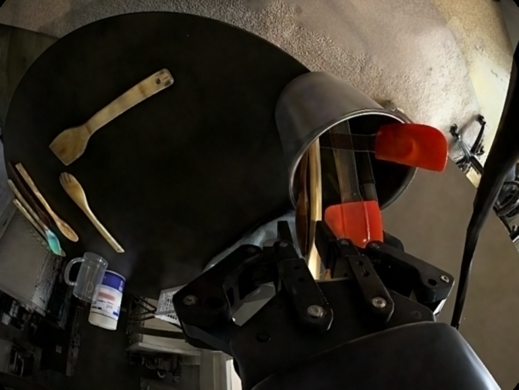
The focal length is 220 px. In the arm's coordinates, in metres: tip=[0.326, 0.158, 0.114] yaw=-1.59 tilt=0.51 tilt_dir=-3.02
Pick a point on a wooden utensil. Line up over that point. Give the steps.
Wooden utensil: pixel (78, 143)
Spot straight below the gripper: (291, 190)
Offset right in the image ≈ -0.343 m
Offset up in the image ≈ 0.004 m
Image right, in the arm's axes = (cos(yaw), sin(yaw)) = (cos(-1.59), sin(-1.59)) = (-0.019, -1.000)
Image up, in the arm's axes = (-sin(yaw), cos(yaw)) = (1.000, -0.019)
Move = offset right × image right + offset up × image up = -0.343 × (-0.019, -1.000) + 0.004 × (1.000, -0.019) = (0.011, 0.343) m
Goal = tip + move = (0.326, 0.158) + (0.011, 0.343) = (0.337, 0.501) m
Length of the move = √(0.011² + 0.343²) = 0.343 m
Lined up to begin with (within 0.02 m)? 0.343 ≥ 0.02, so no
